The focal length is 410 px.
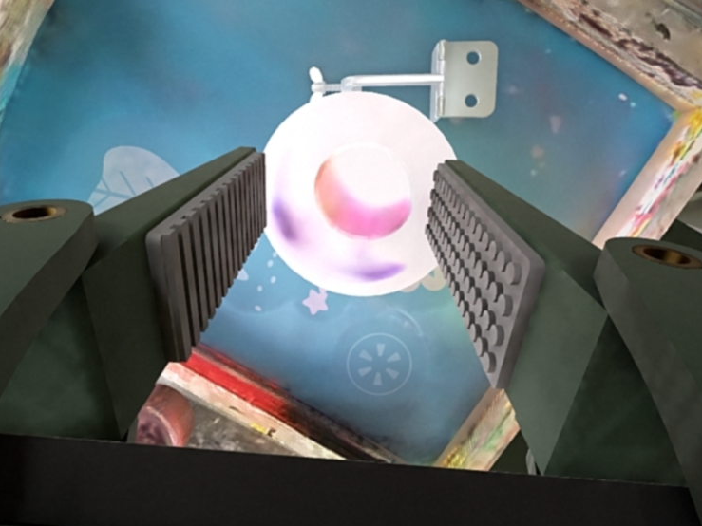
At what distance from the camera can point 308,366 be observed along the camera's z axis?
374 millimetres

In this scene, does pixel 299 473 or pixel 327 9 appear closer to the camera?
pixel 299 473

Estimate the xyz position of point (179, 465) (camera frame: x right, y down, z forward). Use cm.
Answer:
(-1.0, 1.1, 2.2)

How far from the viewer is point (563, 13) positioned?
330mm

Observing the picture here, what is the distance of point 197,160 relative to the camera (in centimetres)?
34.9

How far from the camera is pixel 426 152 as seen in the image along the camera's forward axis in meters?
0.138

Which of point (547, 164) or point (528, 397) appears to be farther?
point (547, 164)

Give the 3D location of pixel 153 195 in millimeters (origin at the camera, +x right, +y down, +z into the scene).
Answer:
(-33, -11, 67)

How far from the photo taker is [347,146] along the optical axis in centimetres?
10.9

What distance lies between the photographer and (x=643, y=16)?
0.312m

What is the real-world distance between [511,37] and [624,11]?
7.5cm

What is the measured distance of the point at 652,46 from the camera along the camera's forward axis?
0.315 meters

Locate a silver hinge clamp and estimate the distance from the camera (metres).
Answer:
(450,74), 0.322 metres

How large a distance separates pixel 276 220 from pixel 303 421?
26.2cm

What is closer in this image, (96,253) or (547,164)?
(96,253)

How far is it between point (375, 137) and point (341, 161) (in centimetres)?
2.9

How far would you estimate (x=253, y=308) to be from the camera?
36.6 centimetres

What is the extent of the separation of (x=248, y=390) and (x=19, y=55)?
340 millimetres
